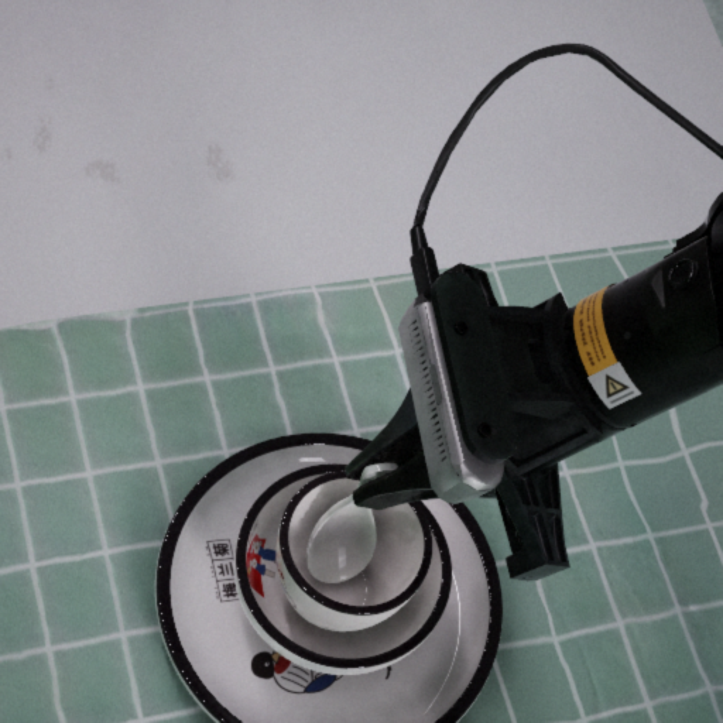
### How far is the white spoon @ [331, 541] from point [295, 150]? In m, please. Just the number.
0.289

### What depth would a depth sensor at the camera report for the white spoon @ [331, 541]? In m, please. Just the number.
0.862

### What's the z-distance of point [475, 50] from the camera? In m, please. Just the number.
1.110

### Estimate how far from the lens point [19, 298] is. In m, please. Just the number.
0.949

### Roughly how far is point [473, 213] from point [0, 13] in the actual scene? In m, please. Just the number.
0.325

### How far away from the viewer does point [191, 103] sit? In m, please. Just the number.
1.041

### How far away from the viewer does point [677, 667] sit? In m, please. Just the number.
0.918

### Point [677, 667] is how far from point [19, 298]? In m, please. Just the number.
0.426

